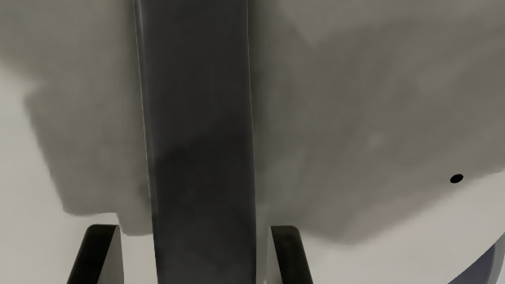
Q1. The spot at pixel (479, 253): how far in front of the fingers, along the direction the hand points?
(1) 0.02 m (2) 0.03 m
A1. 2

Q2. The spot at pixel (321, 267): how far in front of the fingers, along the direction the hand points?
(1) 0.06 m (2) 0.03 m (3) 0.01 m (4) 0.12 m
A2. 2

Q3. Depth to the spot at pixel (498, 31), please.
(1) 0.61 m (2) 0.28 m (3) 0.06 m (4) 0.13 m
A3. 4

Q4. Give the lateral move that would center the gripper on the spot at pixel (321, 267).
(1) 0.04 m to the left (2) 0.04 m to the right
A4. 2

